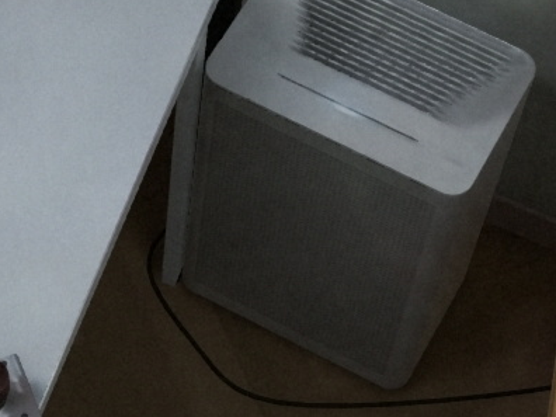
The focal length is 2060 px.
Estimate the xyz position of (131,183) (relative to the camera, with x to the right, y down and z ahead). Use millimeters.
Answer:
(-147, -25, 2069)

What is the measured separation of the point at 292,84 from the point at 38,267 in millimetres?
519

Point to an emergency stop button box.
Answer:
[6, 412]

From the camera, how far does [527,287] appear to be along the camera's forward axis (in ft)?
9.51

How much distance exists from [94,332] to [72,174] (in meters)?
0.76

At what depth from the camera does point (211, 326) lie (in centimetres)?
281.6

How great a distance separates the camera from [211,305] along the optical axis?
2834mm

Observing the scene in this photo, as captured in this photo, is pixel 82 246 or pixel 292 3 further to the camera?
pixel 292 3

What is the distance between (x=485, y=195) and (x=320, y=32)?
30.4cm

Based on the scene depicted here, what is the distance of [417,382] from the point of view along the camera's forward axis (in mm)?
2802

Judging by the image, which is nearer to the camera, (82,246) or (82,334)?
(82,246)

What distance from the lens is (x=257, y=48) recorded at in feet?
8.02

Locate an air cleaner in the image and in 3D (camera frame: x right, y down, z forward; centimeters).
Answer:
(336, 235), at (7.2, 3.3, 253.6)

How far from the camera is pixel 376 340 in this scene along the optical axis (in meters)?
2.69

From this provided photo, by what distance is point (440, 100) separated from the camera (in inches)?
96.21

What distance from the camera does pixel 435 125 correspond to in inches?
95.14

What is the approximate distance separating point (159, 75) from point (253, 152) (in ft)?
1.18

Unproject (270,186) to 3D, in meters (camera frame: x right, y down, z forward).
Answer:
(-0.009, -0.027, 2.522)

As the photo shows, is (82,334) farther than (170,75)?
Yes
